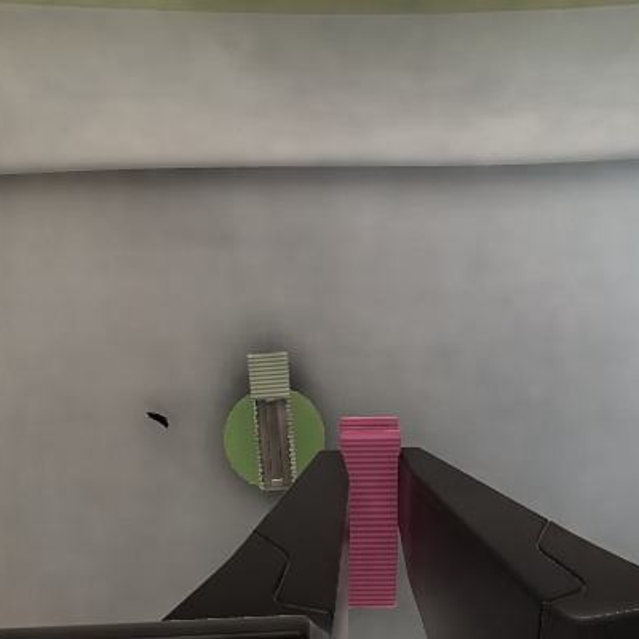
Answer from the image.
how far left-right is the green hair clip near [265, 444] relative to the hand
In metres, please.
left by 0.02
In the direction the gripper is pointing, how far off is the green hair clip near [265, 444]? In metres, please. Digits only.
0.04
